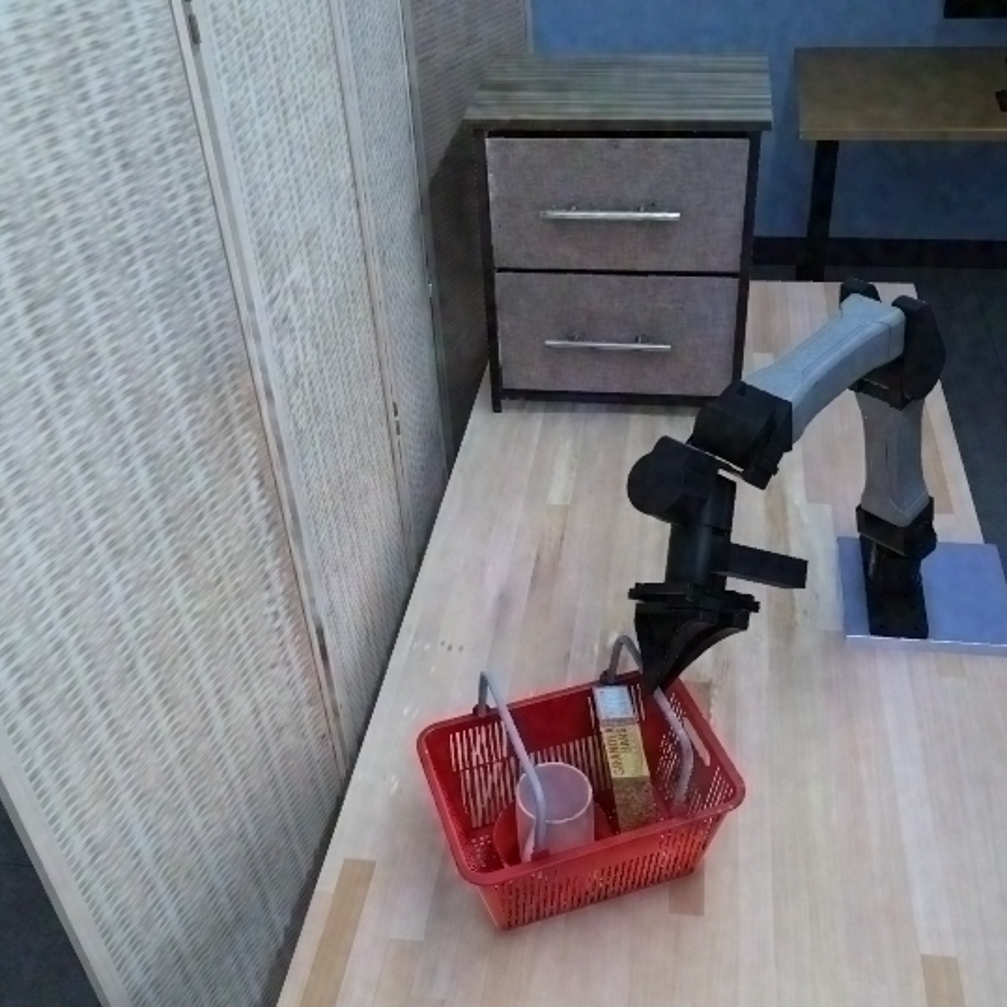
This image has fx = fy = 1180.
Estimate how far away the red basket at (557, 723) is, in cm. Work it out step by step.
Real span ≈ 28.2 cm
Opposite edges: (439, 817), (713, 733)
Span in the image = √((713 − 439)² + (817 − 733)²) = 287 px
Depth = focal length × real span / span in the image = 1180 × 28.2 / 287 = 115.9 cm
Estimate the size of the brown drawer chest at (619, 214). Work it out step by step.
Real span ≈ 53.4 cm
Opposite edges: (615, 52), (625, 403)
Span in the image = √((625 − 615)² + (403 − 52)²) = 351 px
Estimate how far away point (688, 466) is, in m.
1.024
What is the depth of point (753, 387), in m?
1.098
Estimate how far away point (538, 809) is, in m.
1.021
